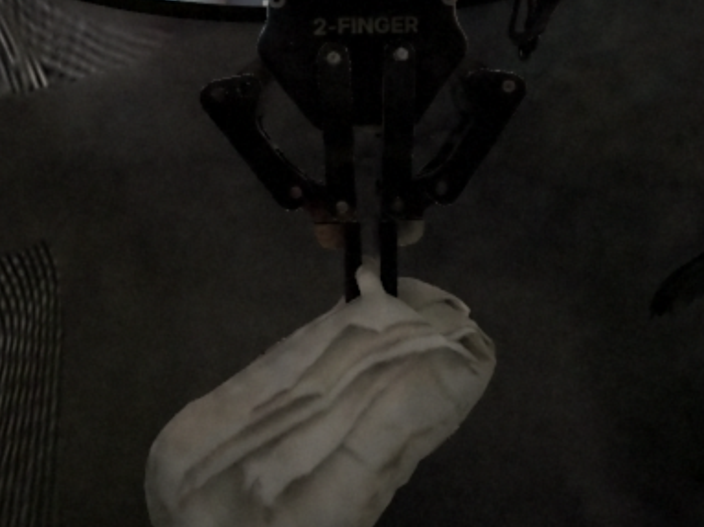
The Euclidean distance from the point at (348, 125) to the white folded cloth @ (311, 437) measures one hundred seven millimetres.
The Euclidean distance from the point at (350, 188) to the point at (157, 302) measures one hundred eighty millimetres.
The Euclidean distance from the point at (96, 208) to the point at (563, 204) measures two hundred forty-eight millimetres.
